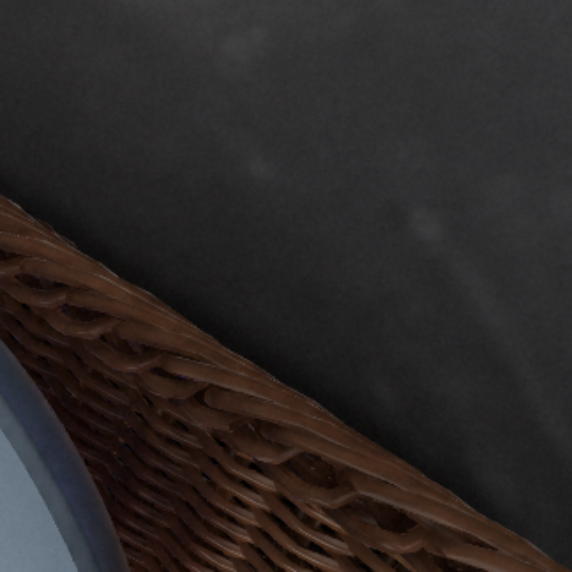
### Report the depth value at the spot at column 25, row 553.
roughly 0.156 metres

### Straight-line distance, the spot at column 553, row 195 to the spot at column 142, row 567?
roughly 0.139 metres

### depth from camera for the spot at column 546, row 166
roughly 0.172 metres

